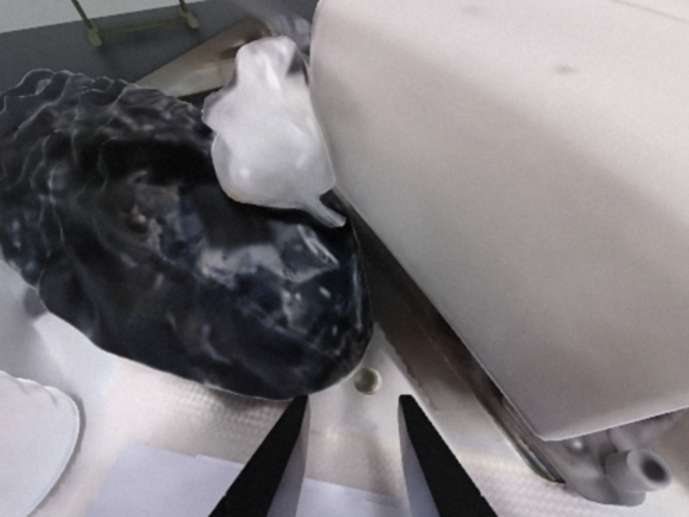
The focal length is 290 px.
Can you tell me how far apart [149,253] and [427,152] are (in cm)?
13.4

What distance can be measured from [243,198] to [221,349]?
2.79 inches

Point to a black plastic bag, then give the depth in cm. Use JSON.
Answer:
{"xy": [86, 173], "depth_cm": 15.8}

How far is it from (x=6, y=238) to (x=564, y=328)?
26.5cm

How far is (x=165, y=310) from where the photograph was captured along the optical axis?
0.143m

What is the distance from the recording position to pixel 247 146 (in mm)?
124

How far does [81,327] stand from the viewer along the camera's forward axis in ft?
0.484

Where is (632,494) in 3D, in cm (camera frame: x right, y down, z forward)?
(11.7, 9.5, 10.7)

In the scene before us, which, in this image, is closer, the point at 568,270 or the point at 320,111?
the point at 568,270

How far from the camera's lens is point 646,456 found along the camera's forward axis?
0.334 ft

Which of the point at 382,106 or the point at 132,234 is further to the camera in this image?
the point at 132,234

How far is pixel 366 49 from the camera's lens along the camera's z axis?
103 mm

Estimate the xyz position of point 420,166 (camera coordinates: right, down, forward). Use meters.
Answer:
(0.024, -0.029, 0.095)

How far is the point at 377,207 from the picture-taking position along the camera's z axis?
0.416 feet

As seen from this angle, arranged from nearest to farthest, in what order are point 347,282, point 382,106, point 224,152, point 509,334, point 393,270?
point 509,334 → point 382,106 → point 224,152 → point 347,282 → point 393,270

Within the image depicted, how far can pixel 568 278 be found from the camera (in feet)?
0.206

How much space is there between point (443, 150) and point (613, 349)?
63mm

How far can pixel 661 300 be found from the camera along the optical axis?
49mm
